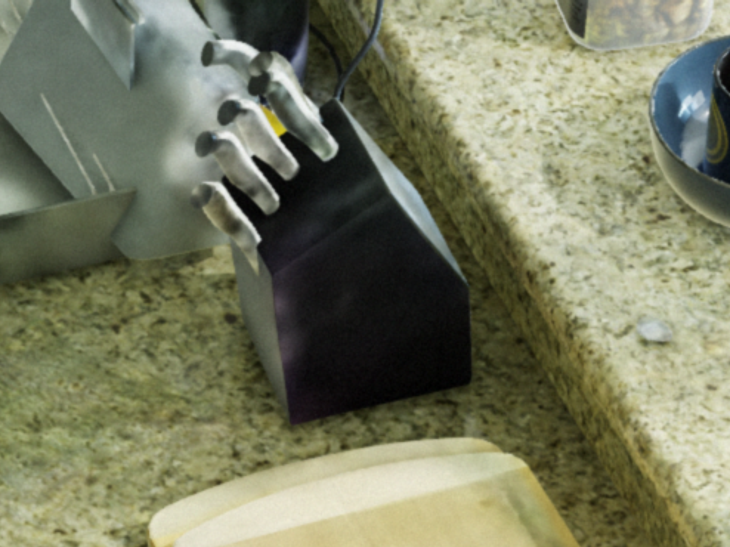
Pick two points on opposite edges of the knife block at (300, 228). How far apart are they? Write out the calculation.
Physical size ≈ 14.4 cm
Endpoints: (233, 259), (407, 181)
Size in pixels = √((407 - 233)² + (259 - 181)²) = 191 px
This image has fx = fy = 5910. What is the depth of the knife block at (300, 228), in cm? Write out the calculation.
Depth = focal length · physical size / size in pixels = 5910 · 14.4 / 191 = 445.6 cm
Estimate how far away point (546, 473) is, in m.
4.45
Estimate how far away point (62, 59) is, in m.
4.63
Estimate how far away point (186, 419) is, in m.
4.48
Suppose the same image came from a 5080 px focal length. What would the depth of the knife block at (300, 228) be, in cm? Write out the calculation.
Depth = focal length · physical size / size in pixels = 5080 · 14.4 / 191 = 383.0 cm
